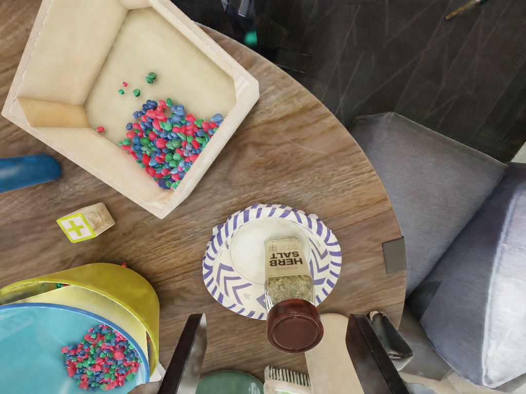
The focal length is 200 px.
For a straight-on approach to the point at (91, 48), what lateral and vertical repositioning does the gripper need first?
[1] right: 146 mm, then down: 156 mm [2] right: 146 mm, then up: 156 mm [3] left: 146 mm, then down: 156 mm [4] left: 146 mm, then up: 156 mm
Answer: [4]
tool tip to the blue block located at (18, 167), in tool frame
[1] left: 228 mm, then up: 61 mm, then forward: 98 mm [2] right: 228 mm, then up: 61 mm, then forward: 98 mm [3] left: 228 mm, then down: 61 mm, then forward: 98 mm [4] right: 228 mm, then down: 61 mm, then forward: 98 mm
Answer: [1]
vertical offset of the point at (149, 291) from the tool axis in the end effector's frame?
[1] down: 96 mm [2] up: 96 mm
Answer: [1]
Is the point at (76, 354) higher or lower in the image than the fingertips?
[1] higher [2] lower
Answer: [2]
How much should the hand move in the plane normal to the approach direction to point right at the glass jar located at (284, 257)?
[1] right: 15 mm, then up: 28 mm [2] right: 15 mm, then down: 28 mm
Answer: [2]
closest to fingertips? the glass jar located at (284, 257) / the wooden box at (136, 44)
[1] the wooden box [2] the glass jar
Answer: [2]
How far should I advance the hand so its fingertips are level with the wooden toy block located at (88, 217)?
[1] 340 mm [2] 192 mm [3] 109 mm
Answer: [3]
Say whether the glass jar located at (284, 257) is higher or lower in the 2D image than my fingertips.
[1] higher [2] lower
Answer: [1]
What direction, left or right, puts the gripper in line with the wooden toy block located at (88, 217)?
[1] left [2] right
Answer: [1]
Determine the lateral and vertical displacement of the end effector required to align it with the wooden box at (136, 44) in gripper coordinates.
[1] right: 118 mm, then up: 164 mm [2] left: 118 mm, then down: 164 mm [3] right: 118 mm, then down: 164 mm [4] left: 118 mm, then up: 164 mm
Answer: [4]
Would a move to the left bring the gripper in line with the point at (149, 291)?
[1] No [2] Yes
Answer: [2]
